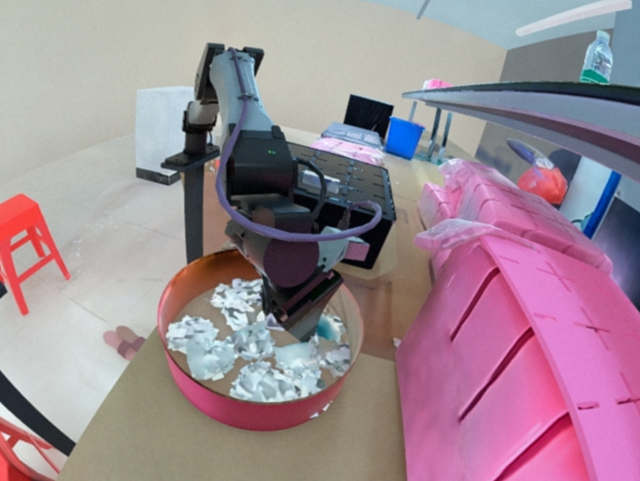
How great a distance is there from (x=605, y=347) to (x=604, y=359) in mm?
28

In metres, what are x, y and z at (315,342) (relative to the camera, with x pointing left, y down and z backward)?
(0.006, 0.145, -0.394)

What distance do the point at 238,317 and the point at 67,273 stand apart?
154.9cm

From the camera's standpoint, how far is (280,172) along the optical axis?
30.3 centimetres

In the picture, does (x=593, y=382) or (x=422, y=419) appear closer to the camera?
(x=593, y=382)

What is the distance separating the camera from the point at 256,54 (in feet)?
1.24

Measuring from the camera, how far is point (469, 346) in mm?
242

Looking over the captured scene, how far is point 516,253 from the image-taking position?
0.845 feet

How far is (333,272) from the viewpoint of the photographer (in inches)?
14.87

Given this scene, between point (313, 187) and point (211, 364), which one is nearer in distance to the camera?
point (211, 364)

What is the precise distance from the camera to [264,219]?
258mm

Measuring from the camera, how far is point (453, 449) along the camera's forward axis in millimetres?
200

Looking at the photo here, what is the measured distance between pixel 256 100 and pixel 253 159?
0.333 feet

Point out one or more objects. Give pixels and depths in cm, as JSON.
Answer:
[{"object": "water bottle", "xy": [593, 69], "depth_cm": 30.6}, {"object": "pink slippers", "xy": [122, 330], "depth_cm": 106.6}, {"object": "pink slotted box", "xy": [603, 301], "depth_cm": 21.5}]

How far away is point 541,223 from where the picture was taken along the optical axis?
0.38 m

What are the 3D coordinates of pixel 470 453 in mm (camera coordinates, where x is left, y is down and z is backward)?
(-129, 181, -176)

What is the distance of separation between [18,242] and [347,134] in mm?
2131

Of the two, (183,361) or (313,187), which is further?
(313,187)
